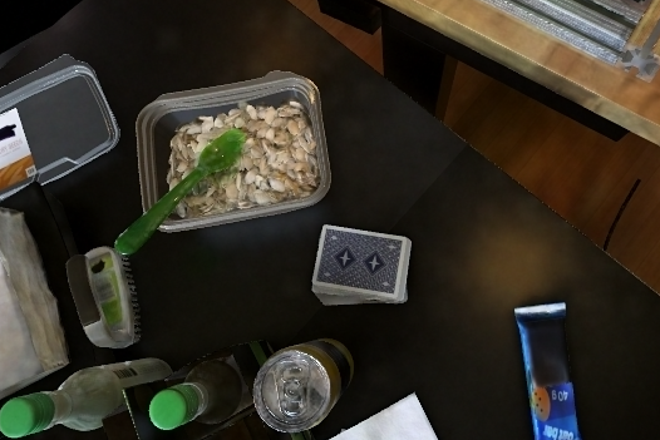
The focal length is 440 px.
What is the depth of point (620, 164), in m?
1.234
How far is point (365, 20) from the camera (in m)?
0.523
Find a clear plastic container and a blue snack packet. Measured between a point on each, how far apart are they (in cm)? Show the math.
Clear plastic container: pixel (33, 120), depth ≈ 50.6 cm
Blue snack packet: pixel (547, 399), depth ≈ 41.4 cm
Gap in the image plane ≈ 62.2 cm
Depth gap = 50.6 − 41.4 = 9.2 cm
Distance = √(gap in the image plane² + depth gap²) = √(62.2² + 9.2²) = 62.9 cm
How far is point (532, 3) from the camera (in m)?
0.432
